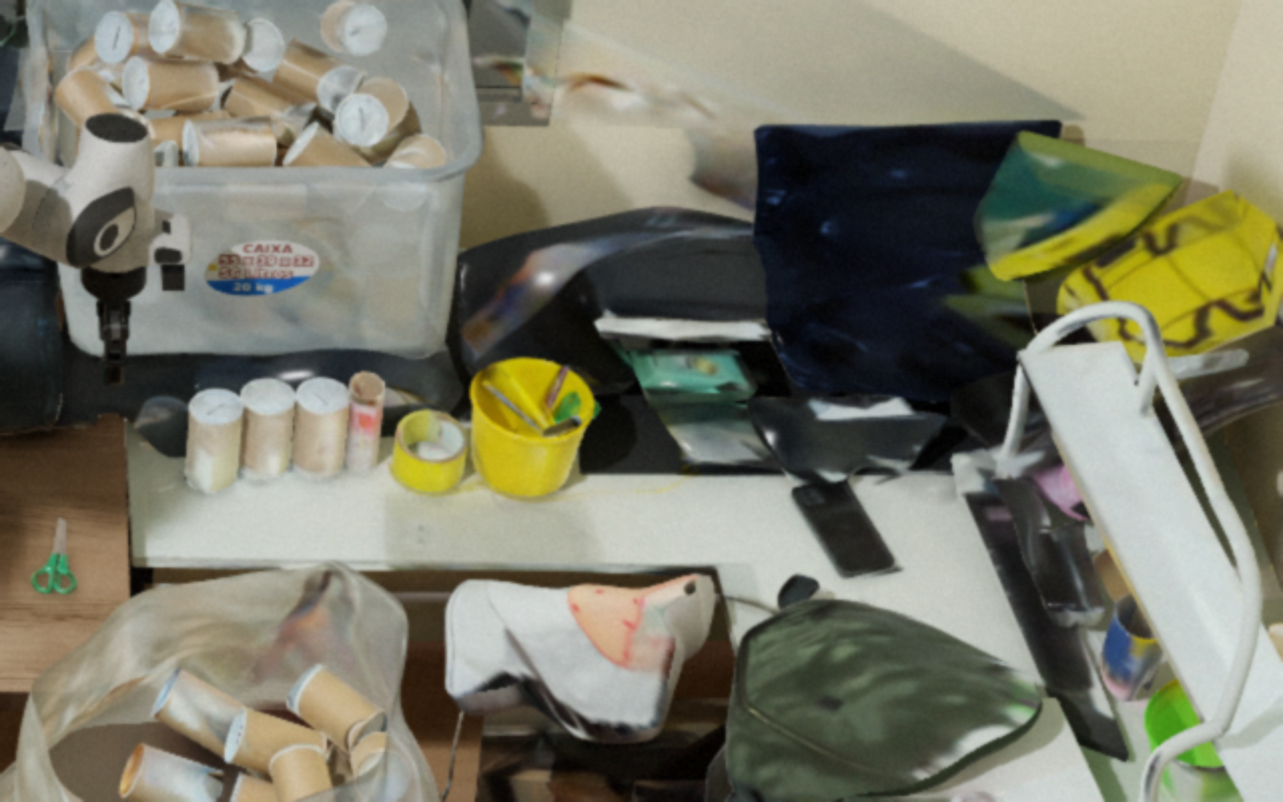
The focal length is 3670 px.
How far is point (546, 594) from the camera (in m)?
4.33
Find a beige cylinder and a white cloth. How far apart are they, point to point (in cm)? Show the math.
Beige cylinder: pixel (209, 434), depth ≈ 437.4 cm
White cloth: pixel (568, 654), depth ≈ 433.3 cm
Offset across the image ≈ 50.2 cm
Depth offset = 437.4 − 433.3 = 4.1 cm
Total distance = √(offset across the image² + depth offset²) = √(50.2² + 4.1²) = 50.4 cm
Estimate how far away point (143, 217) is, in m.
4.10
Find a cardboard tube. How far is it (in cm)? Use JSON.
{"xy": [343, 708], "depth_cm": 411.9}
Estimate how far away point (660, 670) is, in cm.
431.4
